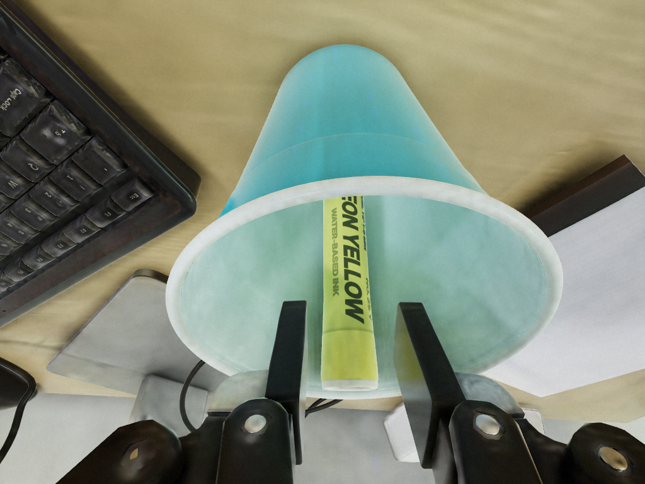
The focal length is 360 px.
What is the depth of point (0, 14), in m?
0.128
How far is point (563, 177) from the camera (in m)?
0.202
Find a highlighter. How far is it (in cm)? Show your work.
Position in the image: (342, 343)
Endpoints: (323, 295), (369, 292)
Span in pixels = √((369 - 323)² + (295 - 292)²) = 46 px
Physical span ≈ 1.6 cm
Depth = focal length · physical span / span in pixels = 360 · 1.6 / 46 = 12.5 cm
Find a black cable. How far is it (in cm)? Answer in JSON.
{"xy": [183, 396], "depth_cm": 30.2}
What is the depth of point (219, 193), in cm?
21.0
